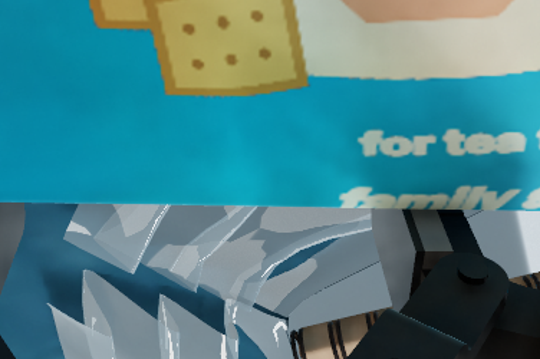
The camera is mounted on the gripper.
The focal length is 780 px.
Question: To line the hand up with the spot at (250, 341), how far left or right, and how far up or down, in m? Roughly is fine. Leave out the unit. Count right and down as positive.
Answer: (+0.01, +0.07)

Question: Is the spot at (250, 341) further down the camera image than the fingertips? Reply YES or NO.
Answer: YES

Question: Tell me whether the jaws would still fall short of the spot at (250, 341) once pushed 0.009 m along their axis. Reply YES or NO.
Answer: YES

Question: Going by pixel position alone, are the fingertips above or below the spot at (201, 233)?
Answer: above

